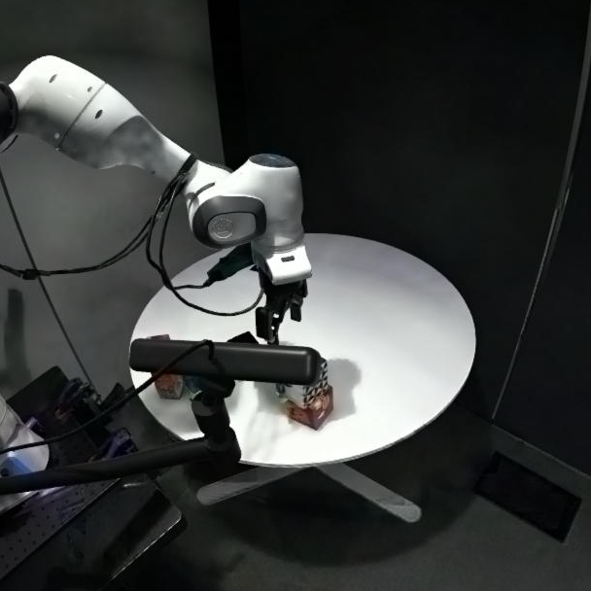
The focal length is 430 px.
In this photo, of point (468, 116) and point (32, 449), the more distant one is point (468, 116).
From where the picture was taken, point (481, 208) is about one hundred thirty-two centimetres away.
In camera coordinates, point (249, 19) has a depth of one hundred sixty-two centimetres.
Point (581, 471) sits one hundred forty-two centimetres from the camera.
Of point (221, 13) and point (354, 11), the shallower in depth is point (354, 11).
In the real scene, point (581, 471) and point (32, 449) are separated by one hundred ninety-one centimetres, point to point.
